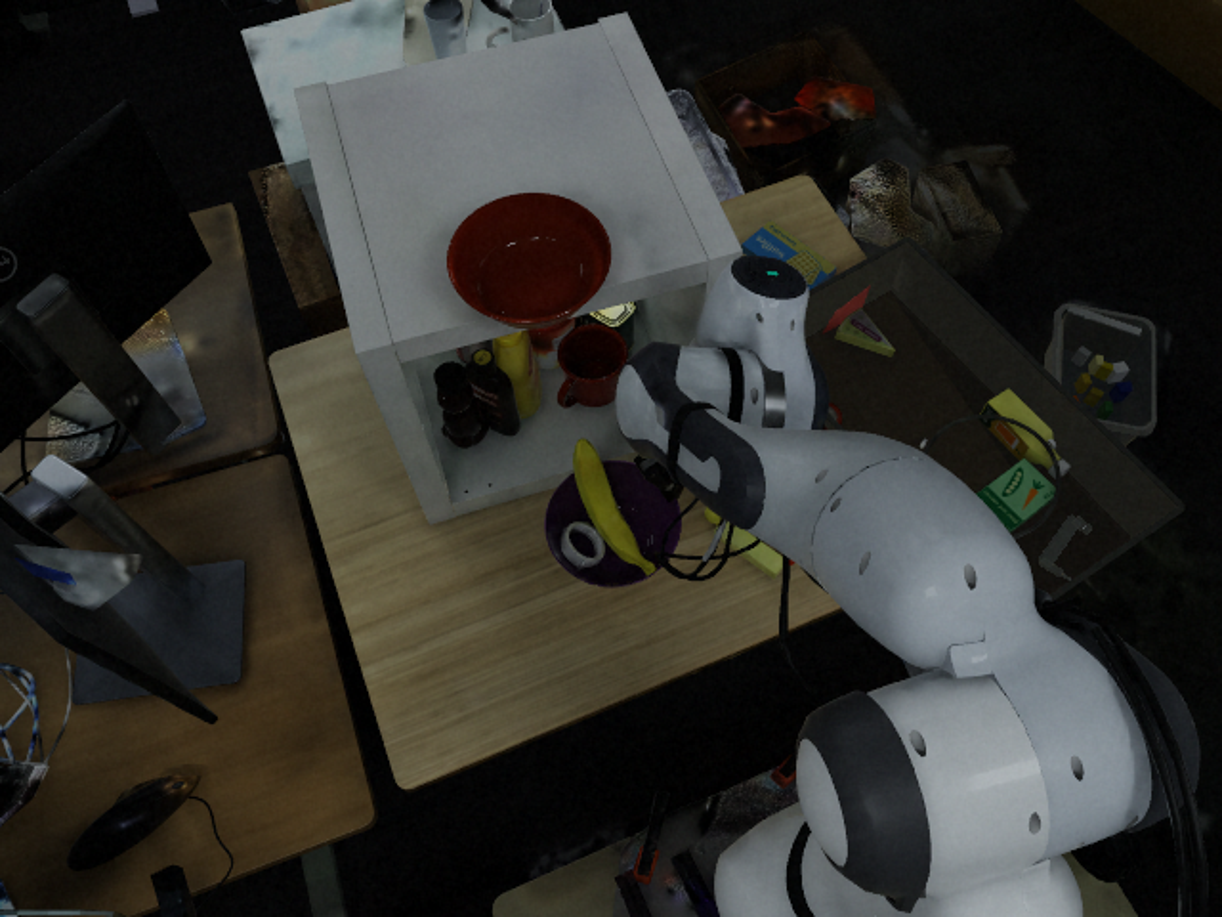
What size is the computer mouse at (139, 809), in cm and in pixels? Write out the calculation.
Actual size: about 17.4 cm
Opposite edges: (79, 870), (174, 775)
Apparent size = sqrt((174 - 79)^2 + (870 - 775)^2) = 134 px
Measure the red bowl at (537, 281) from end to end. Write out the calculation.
Actual size: about 15.0 cm
Opposite edges: (477, 309), (582, 204)
Apparent size = sqrt((582 - 477)^2 + (309 - 204)^2) = 148 px
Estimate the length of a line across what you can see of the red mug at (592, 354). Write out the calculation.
Actual size: about 11.4 cm
Opposite edges: (592, 323), (592, 406)
Apparent size = 406 - 323 = 83 px
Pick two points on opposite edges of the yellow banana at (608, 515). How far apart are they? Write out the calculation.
Actual size: about 15.2 cm
Opposite edges: (574, 448), (633, 563)
Apparent size = sqrt((633 - 574)^2 + (563 - 448)^2) = 129 px
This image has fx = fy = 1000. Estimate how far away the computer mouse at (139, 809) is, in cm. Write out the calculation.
Distance from the camera = focal length * actual size / apparent size = 1000 * 17.4 / 134 = 129.9 cm
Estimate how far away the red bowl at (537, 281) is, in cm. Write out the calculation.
Distance from the camera = focal length * actual size / apparent size = 1000 * 15.0 / 148 = 101.4 cm
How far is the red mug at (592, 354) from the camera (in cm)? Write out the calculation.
Distance from the camera = focal length * actual size / apparent size = 1000 * 11.4 / 83 = 137.3 cm
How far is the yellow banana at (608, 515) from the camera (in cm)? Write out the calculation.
Distance from the camera = focal length * actual size / apparent size = 1000 * 15.2 / 129 = 117.8 cm
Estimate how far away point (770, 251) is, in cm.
154.1
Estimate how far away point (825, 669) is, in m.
2.120
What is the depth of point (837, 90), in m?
2.683
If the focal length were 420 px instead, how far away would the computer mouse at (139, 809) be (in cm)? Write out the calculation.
Distance from the camera = focal length * actual size / apparent size = 420 * 17.4 / 134 = 54.5 cm
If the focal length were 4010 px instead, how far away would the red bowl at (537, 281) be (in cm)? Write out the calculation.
Distance from the camera = focal length * actual size / apparent size = 4010 * 15.0 / 148 = 406.4 cm
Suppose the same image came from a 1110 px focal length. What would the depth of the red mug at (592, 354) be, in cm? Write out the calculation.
Distance from the camera = focal length * actual size / apparent size = 1110 * 11.4 / 83 = 152.5 cm
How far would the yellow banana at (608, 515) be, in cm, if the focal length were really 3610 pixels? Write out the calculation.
Distance from the camera = focal length * actual size / apparent size = 3610 * 15.2 / 129 = 425.4 cm
